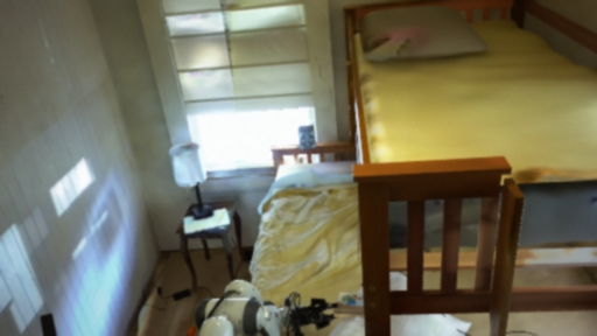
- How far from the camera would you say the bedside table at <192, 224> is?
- The bedside table at <192, 224> sits about 3.46 m away.
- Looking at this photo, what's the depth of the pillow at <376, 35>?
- Somewhere near 2.46 m.
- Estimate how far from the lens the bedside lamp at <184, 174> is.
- Somewhere near 3.33 m.
